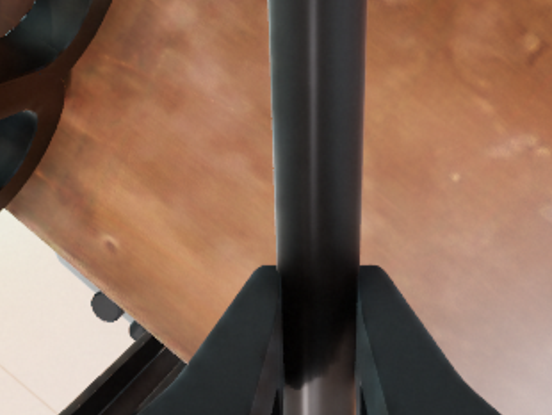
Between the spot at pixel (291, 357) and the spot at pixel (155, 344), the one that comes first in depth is the spot at pixel (291, 357).
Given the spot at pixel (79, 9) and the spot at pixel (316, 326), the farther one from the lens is the spot at pixel (79, 9).
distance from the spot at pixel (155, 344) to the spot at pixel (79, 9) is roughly five hundred forty-five millimetres
